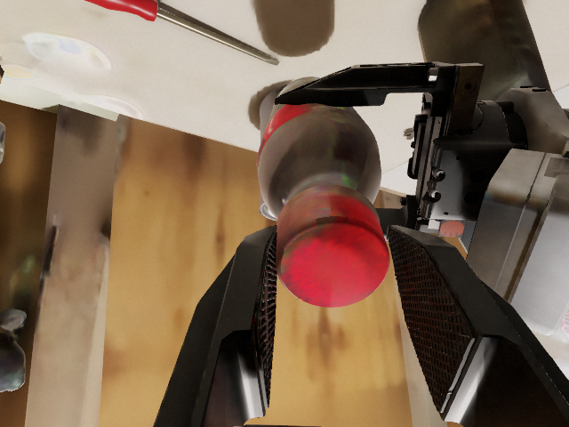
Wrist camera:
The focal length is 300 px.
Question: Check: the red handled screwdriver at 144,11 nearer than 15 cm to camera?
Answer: no

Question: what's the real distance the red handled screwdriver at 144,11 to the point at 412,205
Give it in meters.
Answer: approximately 0.247 m

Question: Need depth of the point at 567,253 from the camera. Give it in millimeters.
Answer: approximately 75 mm

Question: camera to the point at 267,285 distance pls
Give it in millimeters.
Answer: approximately 70 mm

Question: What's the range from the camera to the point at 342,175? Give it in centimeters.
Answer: approximately 11.1 cm

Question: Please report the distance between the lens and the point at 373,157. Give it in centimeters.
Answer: approximately 12.9 cm

